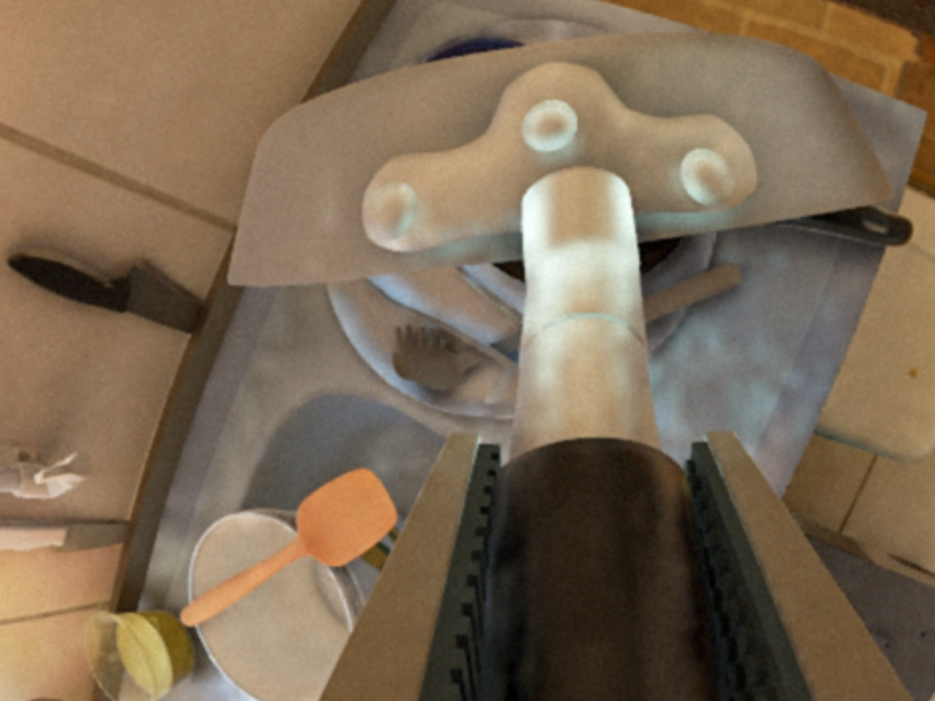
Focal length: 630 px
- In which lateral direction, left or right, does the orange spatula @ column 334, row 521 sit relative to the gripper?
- Left
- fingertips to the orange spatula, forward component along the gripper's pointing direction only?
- 300 mm
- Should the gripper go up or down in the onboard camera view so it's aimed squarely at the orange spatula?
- Down
